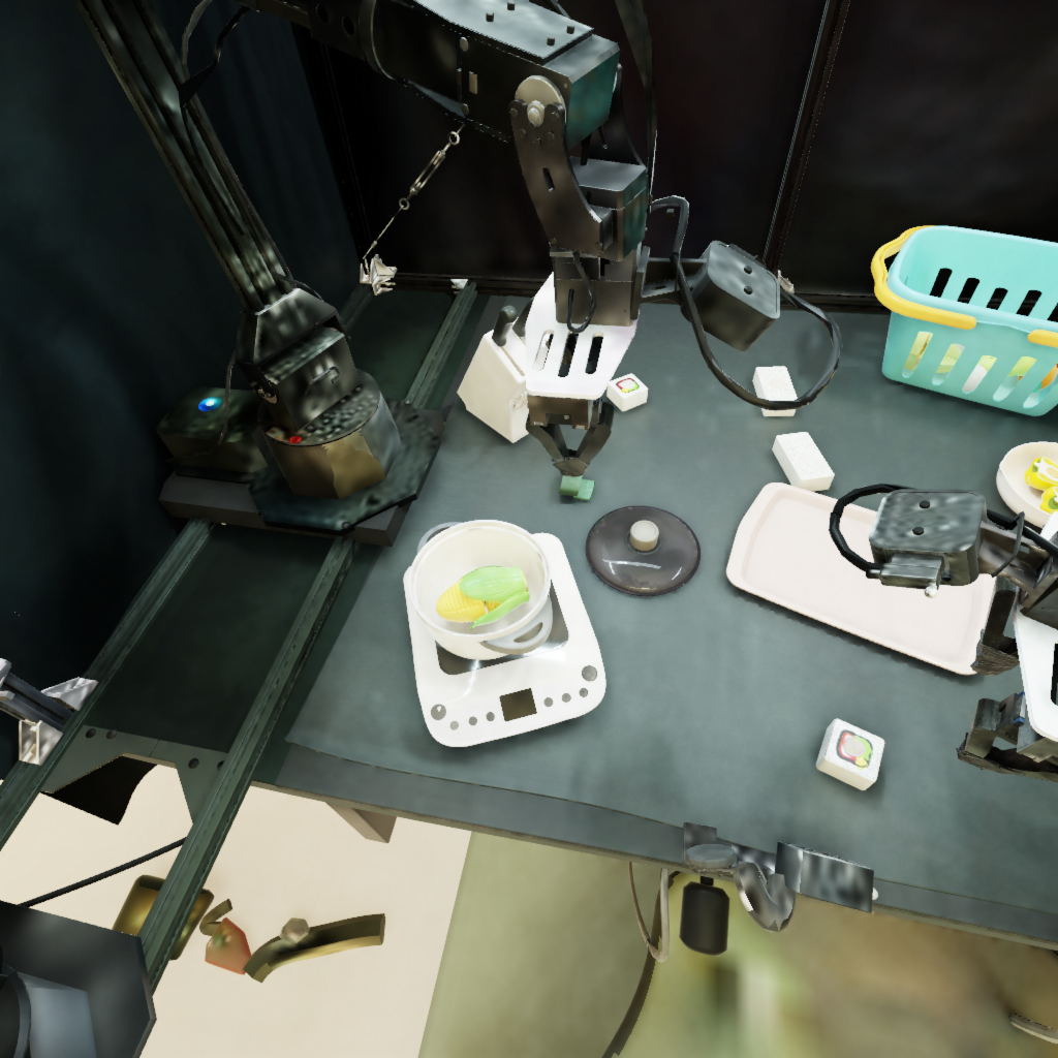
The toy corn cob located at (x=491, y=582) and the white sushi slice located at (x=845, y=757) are 302 mm apart.
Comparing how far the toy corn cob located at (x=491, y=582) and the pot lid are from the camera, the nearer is the toy corn cob.
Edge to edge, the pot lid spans 114 mm.
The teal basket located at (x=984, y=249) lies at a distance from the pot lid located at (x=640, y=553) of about 579 mm.
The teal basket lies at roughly 731 mm from the camera.
